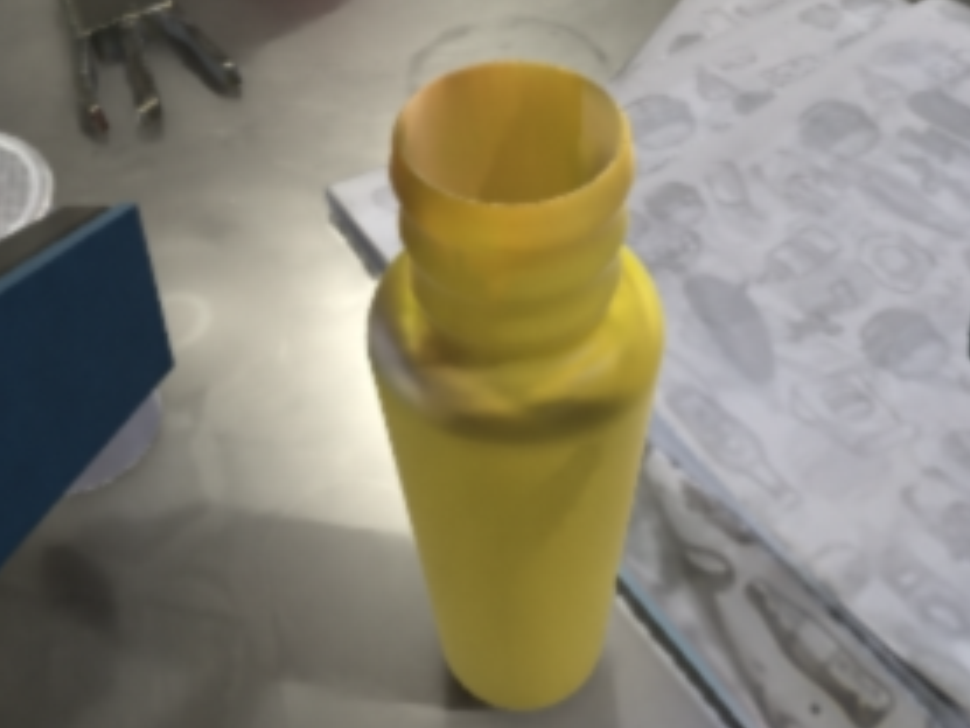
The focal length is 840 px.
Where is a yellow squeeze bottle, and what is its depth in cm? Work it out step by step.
Pixel: (481, 376)
Opposite edges: (375, 385), (654, 385)
Apparent span = 654 - 375 = 279 px
True span ~ 4.8 cm
Depth = focal length * true span / apparent span = 840 * 4.8 / 279 = 14.5 cm
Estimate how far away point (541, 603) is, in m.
0.191
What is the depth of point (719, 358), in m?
0.334
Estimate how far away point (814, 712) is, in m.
0.258
